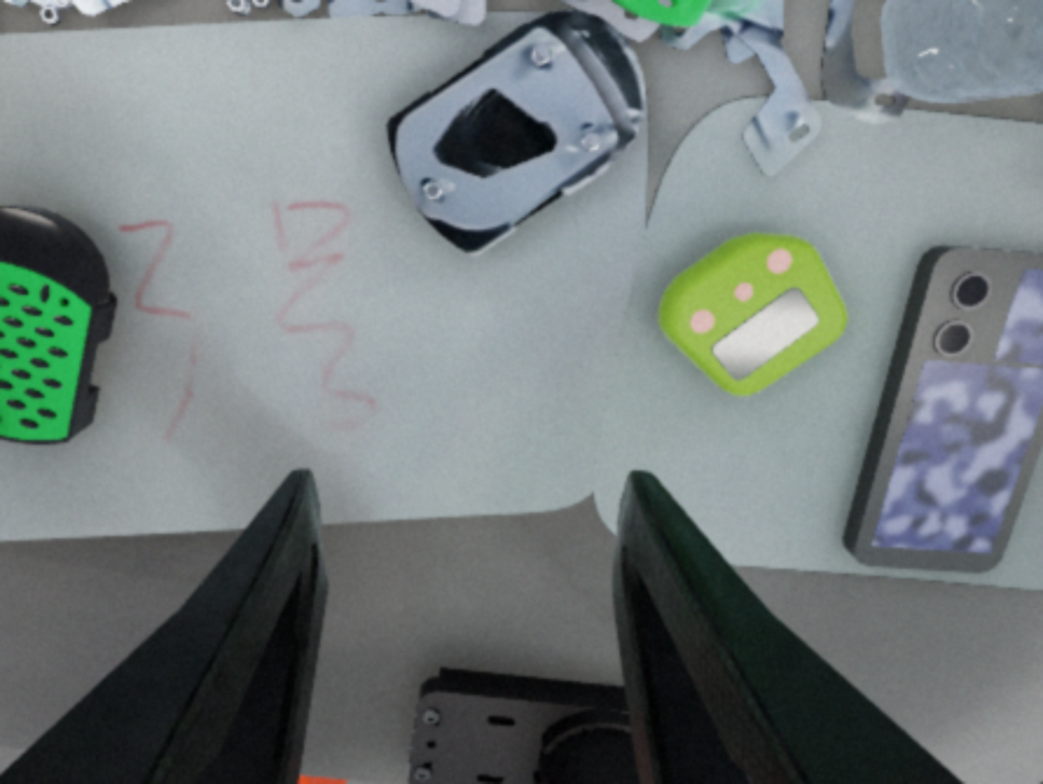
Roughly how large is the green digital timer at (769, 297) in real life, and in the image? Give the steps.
Actual size ≈ 6.8 cm
Endpoints: (685, 354), (822, 263)
Size in the image = √((822 - 685)² + (354 - 263)²) = 164 px
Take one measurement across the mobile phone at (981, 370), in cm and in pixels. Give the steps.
Actual size ≈ 16.2 cm
Endpoints: (927, 570), (1015, 250)
Size in the image = √((1015 - 927)² + (570 - 250)²) = 332 px
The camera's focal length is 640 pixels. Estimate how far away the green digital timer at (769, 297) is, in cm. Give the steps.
Depth = focal length · actual size / size in the image = 640 · 6.8 / 164 = 26.5 cm
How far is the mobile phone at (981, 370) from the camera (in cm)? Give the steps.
Depth = focal length · actual size / size in the image = 640 · 16.2 / 332 = 31.2 cm
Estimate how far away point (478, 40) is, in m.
0.27
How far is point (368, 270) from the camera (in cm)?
29.2
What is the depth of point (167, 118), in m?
0.27
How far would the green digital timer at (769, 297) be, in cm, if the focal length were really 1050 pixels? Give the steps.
Depth = focal length · actual size / size in the image = 1050 · 6.8 / 164 = 43.5 cm
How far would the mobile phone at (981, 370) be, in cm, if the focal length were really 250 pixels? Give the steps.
Depth = focal length · actual size / size in the image = 250 · 16.2 / 332 = 12.2 cm
